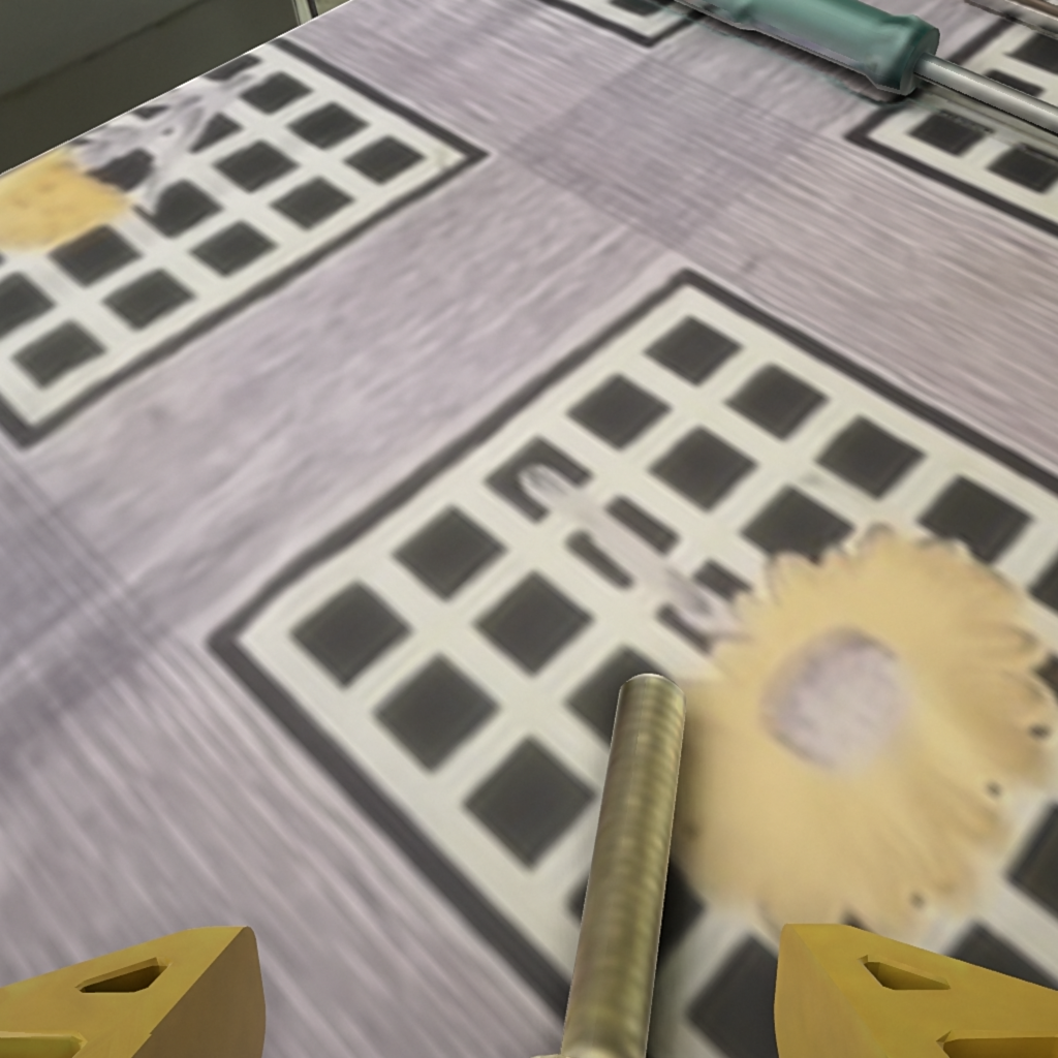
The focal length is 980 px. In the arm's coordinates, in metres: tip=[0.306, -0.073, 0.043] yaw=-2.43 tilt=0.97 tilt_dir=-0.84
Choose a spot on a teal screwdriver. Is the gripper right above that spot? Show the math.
Teal screwdriver: at (809, 25)
Spot straight below the gripper: (531, 1025)
Error right in the picture ~ 0.067 m
Error up in the picture ~ 0.208 m
Picture right, in the arm's axes = (cos(yaw), sin(yaw)) = (cos(-2.43), sin(-2.43)) = (-0.757, -0.653)
Picture up, in the arm's axes = (-sin(yaw), cos(yaw)) = (0.653, -0.757)
Move = error right * picture right + error up * picture up = 0.067 * (-0.757, -0.653) + 0.208 * (0.653, -0.757) = (0.085, -0.201) m
Target = tip + move = (0.306, -0.073) + (0.085, -0.201) = (0.391, -0.274) m
Distance to move = sqrt(0.085**2 + (-0.201)**2) = 0.218 m
Lined up (within 0.02 m)? 0.218 >= 0.02, so no
